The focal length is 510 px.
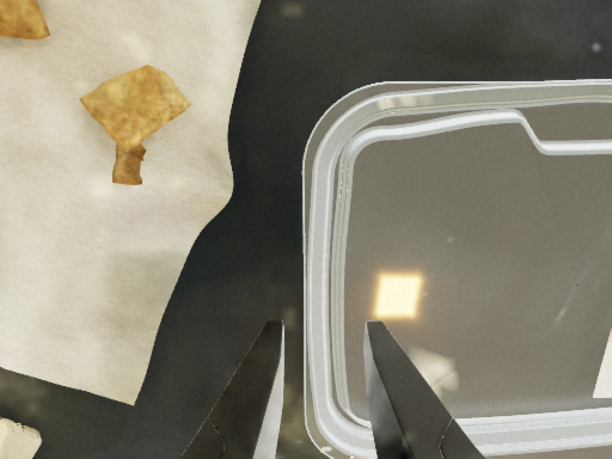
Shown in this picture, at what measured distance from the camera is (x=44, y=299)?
14.1 cm

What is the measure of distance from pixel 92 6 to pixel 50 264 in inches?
2.69

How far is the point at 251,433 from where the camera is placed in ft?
0.304

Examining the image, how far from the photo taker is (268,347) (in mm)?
116

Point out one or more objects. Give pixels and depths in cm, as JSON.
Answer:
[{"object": "cereal square", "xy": [127, 165], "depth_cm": 13.2}]

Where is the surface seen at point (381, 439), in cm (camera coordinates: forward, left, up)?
(11.0, -1.7, -4.6)

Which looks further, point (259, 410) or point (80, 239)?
point (80, 239)

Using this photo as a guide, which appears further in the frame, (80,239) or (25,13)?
(80,239)

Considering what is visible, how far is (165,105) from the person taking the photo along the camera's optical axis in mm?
125

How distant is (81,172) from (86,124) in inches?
0.50

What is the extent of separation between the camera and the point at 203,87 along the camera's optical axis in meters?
0.127

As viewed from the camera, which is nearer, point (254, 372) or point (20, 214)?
point (254, 372)

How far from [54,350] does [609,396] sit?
180 mm

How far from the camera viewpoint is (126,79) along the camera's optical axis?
123 mm

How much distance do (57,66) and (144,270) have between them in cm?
5.6

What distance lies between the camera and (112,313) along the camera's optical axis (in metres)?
0.144

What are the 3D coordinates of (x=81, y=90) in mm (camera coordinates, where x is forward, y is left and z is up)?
(126, 56, 35)

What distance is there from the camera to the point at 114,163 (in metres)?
0.132
